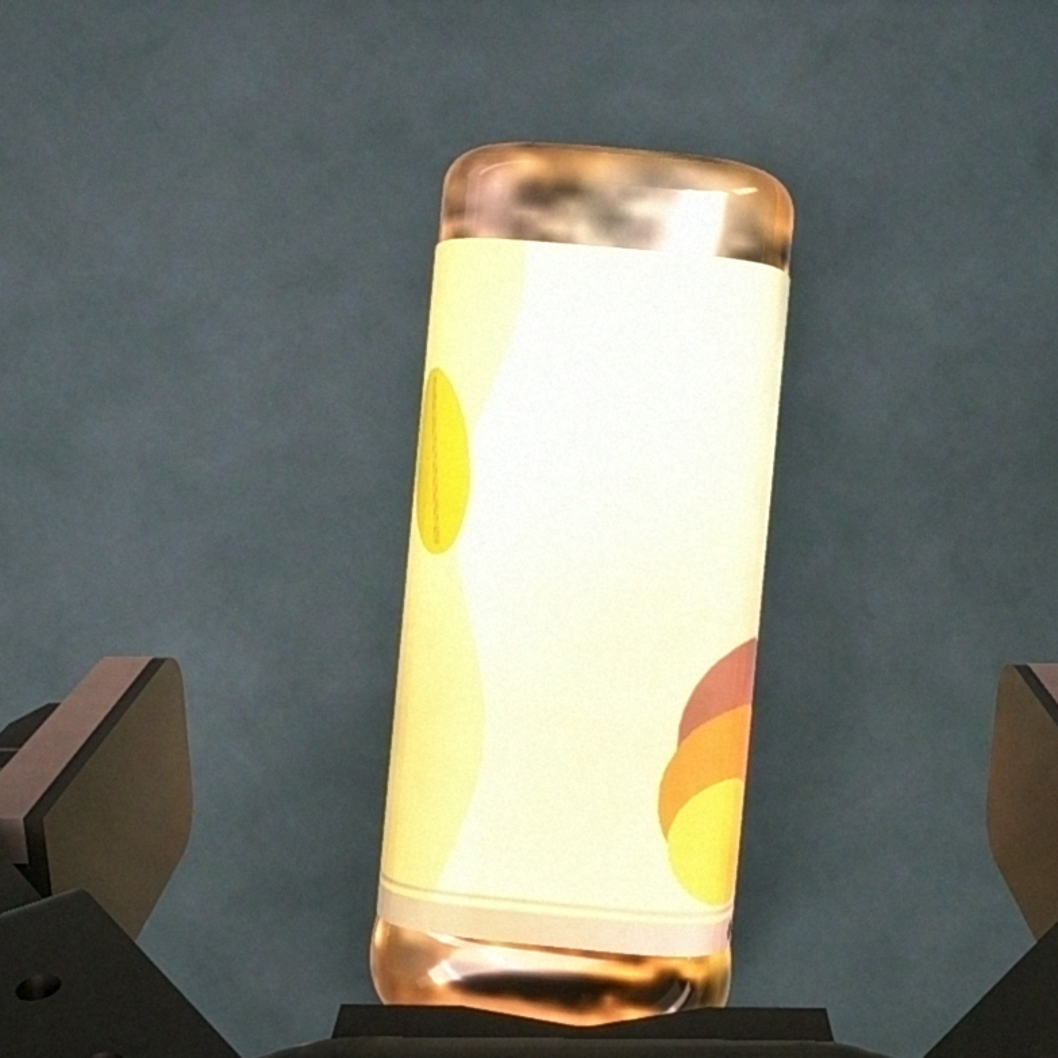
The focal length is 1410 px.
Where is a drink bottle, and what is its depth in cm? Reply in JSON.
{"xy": [585, 828], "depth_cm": 21.8}
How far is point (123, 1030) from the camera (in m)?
0.076
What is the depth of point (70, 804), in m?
0.116
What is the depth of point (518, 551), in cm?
21.8
